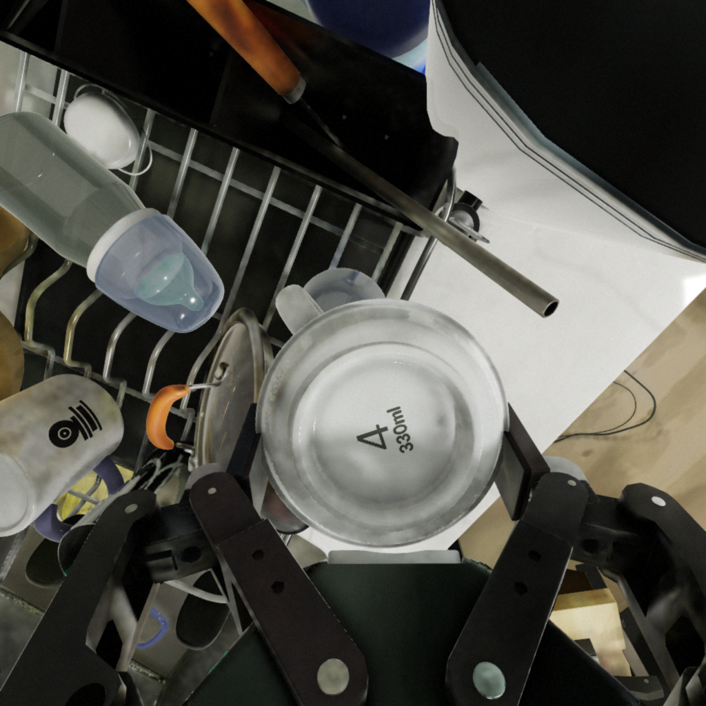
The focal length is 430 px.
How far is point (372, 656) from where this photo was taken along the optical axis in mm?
79

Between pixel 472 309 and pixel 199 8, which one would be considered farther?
pixel 472 309

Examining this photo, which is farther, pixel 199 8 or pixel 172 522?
pixel 199 8

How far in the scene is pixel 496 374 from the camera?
0.137 meters

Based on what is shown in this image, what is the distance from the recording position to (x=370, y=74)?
0.193m

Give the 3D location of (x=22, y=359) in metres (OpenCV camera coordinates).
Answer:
(-0.264, 0.005, 0.345)

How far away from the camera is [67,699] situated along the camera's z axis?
0.233 ft

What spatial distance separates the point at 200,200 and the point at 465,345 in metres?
0.300

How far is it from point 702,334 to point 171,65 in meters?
1.497

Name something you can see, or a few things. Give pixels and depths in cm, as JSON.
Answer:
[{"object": "orange handled utensil", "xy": [249, 35], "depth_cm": 17.6}, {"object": "grey metallic tube", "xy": [520, 287], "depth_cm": 14.6}]

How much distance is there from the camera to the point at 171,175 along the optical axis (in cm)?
35.0

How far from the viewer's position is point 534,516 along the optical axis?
0.348ft

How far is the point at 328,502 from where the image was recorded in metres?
0.123

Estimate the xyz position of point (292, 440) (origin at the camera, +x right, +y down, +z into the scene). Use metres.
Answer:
(-0.017, 0.025, 0.121)

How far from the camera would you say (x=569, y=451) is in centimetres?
140.9

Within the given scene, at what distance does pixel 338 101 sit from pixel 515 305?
8.17 inches

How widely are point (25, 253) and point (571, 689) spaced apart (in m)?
0.393

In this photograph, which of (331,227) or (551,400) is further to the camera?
(551,400)
